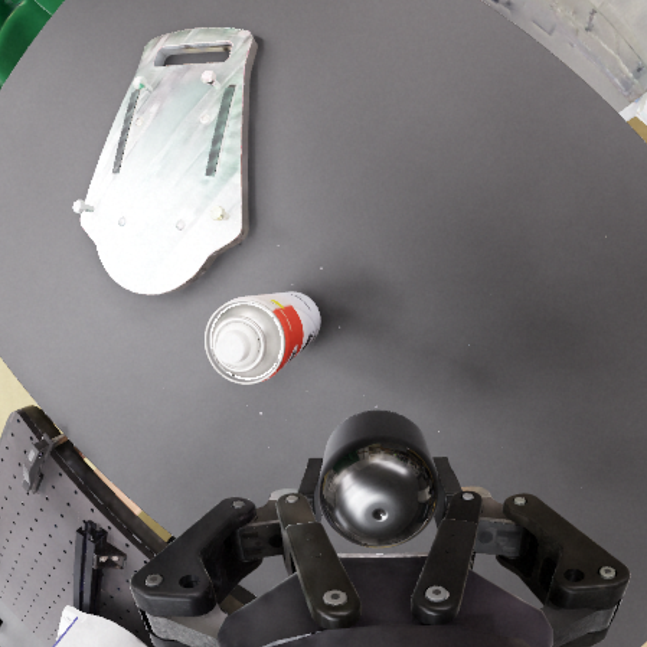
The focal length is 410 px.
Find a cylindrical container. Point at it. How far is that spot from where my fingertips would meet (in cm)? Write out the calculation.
Where the fingertips would meet: at (378, 475), depth ≈ 18.7 cm
Cylindrical container: at (268, 333), depth ≈ 22.8 cm
Forward = object depth − fingertip depth = 22.8 − 18.7 = 4.1 cm
Right of the fingertips ≈ -6.1 cm
Down from the fingertips ≈ -6.8 cm
Total distance = √(forward² + right² + down²) = √(4.1² + (-6.1)² + (-6.8)²) = 10.0 cm
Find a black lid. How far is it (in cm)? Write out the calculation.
Location: (391, 454)
Edge pixels: (320, 479), (438, 479)
Apparent size = 438 − 320 = 118 px
True size ≈ 4.7 cm
Depth = focal length × true size / apparent size = 410 × 4.7 / 118 = 16.3 cm
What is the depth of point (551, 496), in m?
0.393
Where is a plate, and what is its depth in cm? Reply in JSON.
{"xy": [150, 163], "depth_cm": 33.2}
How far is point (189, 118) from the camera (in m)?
0.326
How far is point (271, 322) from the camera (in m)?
0.231
